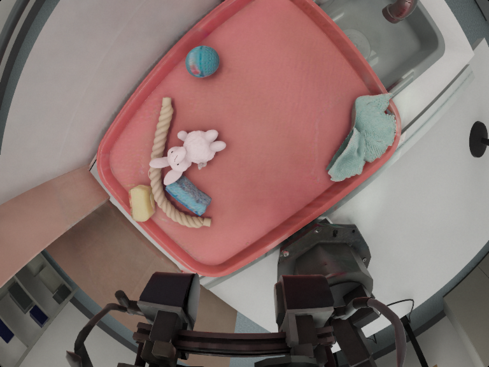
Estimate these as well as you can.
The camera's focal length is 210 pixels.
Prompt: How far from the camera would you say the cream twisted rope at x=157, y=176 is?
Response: around 0.280 m

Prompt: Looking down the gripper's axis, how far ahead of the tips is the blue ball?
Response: around 0.159 m

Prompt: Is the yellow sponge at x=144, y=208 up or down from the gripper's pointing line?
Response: down

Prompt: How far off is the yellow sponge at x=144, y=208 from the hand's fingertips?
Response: around 0.219 m

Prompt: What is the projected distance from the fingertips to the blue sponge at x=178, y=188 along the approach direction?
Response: around 0.166 m

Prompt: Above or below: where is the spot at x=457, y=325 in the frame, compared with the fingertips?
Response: below

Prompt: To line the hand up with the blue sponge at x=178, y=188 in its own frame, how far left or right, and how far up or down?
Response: 0.086 m left, 0.020 m down

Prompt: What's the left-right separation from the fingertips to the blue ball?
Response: 0.049 m left

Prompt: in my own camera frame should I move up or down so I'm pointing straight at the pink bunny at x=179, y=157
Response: up

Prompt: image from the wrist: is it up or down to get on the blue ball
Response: up

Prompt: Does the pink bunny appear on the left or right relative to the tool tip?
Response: left

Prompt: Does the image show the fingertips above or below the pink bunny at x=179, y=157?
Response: below

